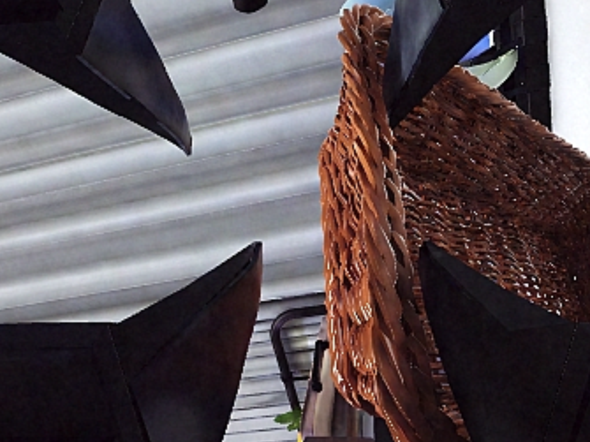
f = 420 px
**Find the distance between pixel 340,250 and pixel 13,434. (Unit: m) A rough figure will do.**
0.12 metres

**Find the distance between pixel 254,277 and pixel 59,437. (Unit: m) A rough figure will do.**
0.06 metres

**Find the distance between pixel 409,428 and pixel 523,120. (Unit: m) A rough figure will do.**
0.21 metres

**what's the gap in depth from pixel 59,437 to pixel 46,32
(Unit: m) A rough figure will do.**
0.05 metres

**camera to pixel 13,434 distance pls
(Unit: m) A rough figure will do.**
0.07 metres

